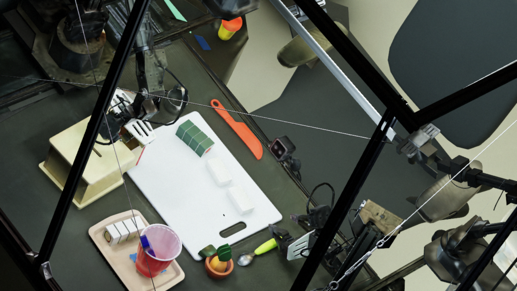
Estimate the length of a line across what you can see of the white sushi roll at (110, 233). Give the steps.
True span: about 5.1 cm
Edges: (105, 226), (117, 243)
Span in the image = sqrt((117 - 105)^2 + (243 - 226)^2) = 21 px
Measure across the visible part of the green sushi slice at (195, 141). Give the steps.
True span: about 5.0 cm
Edges: (190, 147), (204, 133)
Span in the image = sqrt((204 - 190)^2 + (147 - 133)^2) = 20 px
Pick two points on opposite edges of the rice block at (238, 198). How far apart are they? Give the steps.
True span: about 7.6 cm
Edges: (231, 187), (248, 213)
Span in the image = sqrt((248 - 231)^2 + (213 - 187)^2) = 31 px
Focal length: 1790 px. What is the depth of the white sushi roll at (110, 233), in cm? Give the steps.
Depth = focal length * true span / span in the image = 1790 * 5.1 / 21 = 434.7 cm
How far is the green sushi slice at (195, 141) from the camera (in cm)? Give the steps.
Depth = focal length * true span / span in the image = 1790 * 5.0 / 20 = 447.5 cm
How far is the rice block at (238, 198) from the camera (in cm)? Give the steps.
Depth = focal length * true span / span in the image = 1790 * 7.6 / 31 = 438.8 cm
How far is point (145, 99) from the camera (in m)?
4.075
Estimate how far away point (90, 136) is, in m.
3.664
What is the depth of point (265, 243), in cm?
428.9
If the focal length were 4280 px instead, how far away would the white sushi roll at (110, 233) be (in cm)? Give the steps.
Depth = focal length * true span / span in the image = 4280 * 5.1 / 21 = 1039.4 cm
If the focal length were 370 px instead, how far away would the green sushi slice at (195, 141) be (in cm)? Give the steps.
Depth = focal length * true span / span in the image = 370 * 5.0 / 20 = 92.5 cm
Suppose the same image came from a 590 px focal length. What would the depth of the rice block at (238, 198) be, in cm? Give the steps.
Depth = focal length * true span / span in the image = 590 * 7.6 / 31 = 144.6 cm
